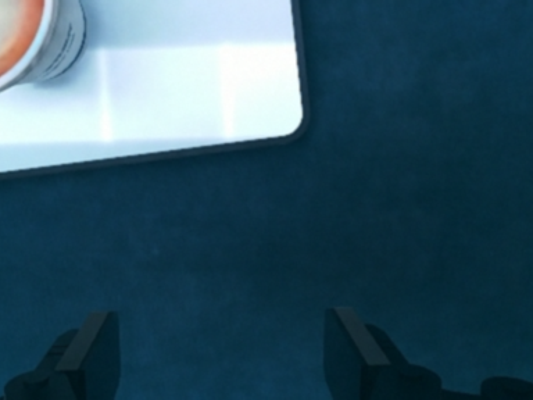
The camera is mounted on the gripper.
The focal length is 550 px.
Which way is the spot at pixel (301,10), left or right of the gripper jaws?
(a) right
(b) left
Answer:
(a)
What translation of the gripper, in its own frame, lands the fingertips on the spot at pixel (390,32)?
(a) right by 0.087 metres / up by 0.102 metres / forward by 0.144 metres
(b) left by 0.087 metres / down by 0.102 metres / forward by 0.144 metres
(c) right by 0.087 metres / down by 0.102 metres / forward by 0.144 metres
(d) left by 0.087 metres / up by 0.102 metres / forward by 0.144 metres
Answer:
(a)
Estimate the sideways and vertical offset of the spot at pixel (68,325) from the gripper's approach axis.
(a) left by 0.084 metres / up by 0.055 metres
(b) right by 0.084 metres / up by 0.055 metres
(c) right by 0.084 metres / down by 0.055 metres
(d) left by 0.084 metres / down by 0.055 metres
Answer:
(d)
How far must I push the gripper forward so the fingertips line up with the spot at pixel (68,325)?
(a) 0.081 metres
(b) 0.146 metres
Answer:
(b)
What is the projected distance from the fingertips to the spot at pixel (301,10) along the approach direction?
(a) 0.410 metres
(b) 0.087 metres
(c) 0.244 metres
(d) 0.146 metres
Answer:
(d)
